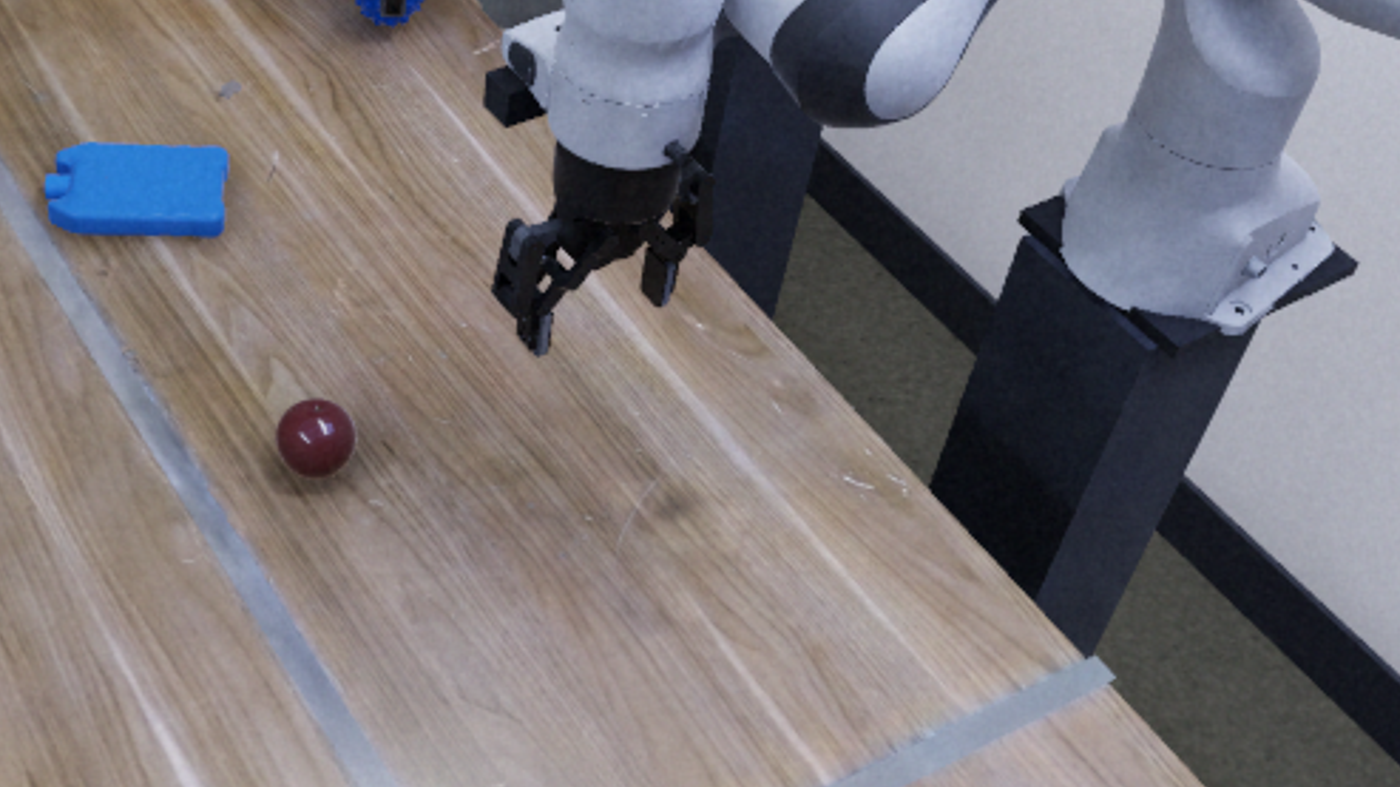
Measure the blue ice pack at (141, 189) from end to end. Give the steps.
True span ≈ 13.6 cm
Edges: (45, 187), (221, 191)
Span in the image = sqrt((221 - 45)^2 + (191 - 187)^2) = 176 px
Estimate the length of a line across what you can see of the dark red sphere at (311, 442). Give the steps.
True span ≈ 5.5 cm
Edges: (287, 467), (344, 409)
Span in the image = sqrt((344 - 287)^2 + (467 - 409)^2) = 81 px
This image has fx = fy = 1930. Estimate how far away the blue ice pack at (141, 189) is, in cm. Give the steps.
Distance from the camera = focal length * true span / span in the image = 1930 * 13.6 / 176 = 149.1 cm
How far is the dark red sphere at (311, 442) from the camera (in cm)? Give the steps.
Distance from the camera = focal length * true span / span in the image = 1930 * 5.5 / 81 = 131.0 cm
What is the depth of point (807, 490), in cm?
134.0
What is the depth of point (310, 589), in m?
1.255
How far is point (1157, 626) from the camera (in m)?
2.343
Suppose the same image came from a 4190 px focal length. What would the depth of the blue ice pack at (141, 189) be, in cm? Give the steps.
Distance from the camera = focal length * true span / span in the image = 4190 * 13.6 / 176 = 323.8 cm
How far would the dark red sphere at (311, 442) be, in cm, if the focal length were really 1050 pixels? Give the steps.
Distance from the camera = focal length * true span / span in the image = 1050 * 5.5 / 81 = 71.3 cm
